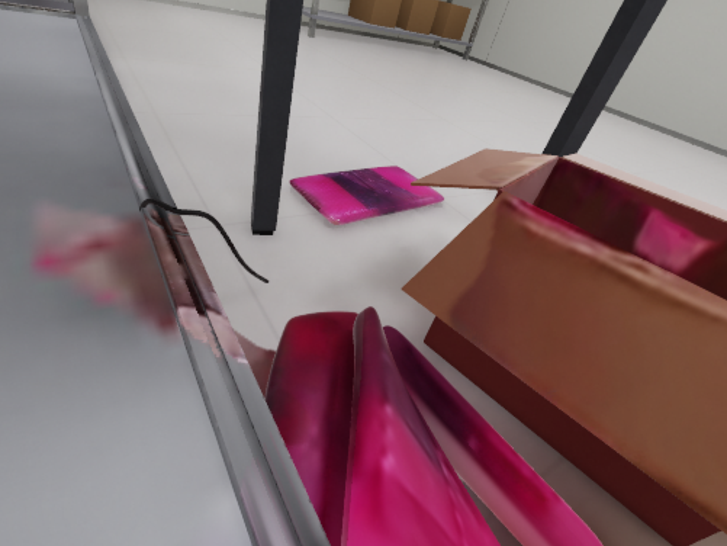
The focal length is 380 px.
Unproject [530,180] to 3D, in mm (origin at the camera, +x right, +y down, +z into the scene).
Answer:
(231, -130, 545)

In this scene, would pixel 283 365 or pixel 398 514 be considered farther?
pixel 283 365

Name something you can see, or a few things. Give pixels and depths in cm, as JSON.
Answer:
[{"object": "pink bag", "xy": [447, 542], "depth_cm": 26.6}, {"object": "open cardboard box", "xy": [703, 445], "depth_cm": 33.5}]

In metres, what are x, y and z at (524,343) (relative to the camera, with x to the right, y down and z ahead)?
(0.160, 0.070, 0.398)

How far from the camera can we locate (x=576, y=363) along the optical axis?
0.379 m

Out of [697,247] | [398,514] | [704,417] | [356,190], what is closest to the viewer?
[398,514]

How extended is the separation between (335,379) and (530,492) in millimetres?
194

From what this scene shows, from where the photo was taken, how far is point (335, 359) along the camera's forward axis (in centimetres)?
41.5

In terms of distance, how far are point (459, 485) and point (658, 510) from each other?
28.1 centimetres

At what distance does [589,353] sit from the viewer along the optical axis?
1.239 feet

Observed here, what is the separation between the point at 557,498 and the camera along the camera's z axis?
1.116ft

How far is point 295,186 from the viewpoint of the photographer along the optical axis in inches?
34.28

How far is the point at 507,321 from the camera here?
1.341 ft

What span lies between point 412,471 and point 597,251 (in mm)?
282

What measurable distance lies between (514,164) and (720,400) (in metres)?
0.359

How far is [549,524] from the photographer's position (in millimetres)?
329

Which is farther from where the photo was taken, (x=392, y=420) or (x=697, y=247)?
(x=697, y=247)

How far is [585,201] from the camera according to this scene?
2.059 feet
